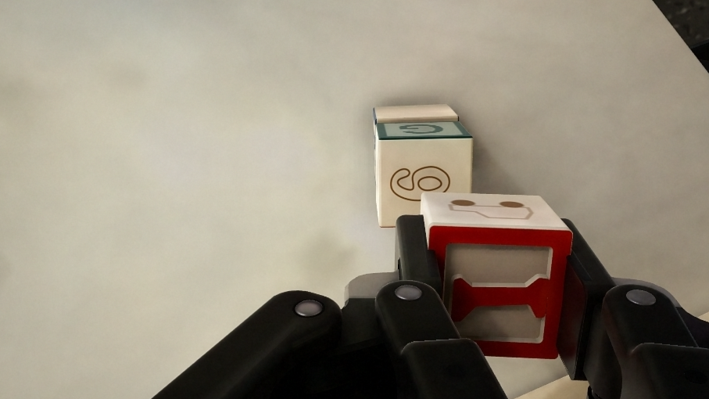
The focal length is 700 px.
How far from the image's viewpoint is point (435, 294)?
126mm

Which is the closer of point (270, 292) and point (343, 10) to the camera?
point (343, 10)

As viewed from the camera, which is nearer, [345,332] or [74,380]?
[345,332]

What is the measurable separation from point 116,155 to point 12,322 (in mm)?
94

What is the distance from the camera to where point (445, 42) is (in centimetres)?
27.2

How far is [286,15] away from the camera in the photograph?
0.269 m

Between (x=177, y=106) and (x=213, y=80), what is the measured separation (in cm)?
1.9

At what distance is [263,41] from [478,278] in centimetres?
15.6

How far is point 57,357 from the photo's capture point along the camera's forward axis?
309 mm

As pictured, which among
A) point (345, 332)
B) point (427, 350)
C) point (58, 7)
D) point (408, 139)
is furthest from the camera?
point (58, 7)

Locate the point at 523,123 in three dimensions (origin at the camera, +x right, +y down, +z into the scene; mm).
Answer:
(67, -30, 280)

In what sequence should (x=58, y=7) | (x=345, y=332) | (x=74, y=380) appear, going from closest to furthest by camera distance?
(x=345, y=332) → (x=58, y=7) → (x=74, y=380)

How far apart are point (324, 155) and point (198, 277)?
0.077 metres

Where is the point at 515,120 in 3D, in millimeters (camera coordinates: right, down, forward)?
(64, -31, 280)

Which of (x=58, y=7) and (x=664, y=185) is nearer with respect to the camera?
(x=58, y=7)

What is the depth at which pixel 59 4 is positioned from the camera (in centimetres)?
26.7

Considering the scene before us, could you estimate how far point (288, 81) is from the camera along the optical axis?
0.276 metres

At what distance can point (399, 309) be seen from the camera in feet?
0.397

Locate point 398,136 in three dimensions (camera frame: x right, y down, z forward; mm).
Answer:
(14, -20, 223)

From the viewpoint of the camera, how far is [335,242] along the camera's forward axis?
0.294m

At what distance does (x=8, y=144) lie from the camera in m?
0.282

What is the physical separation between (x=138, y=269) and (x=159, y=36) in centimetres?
9.9
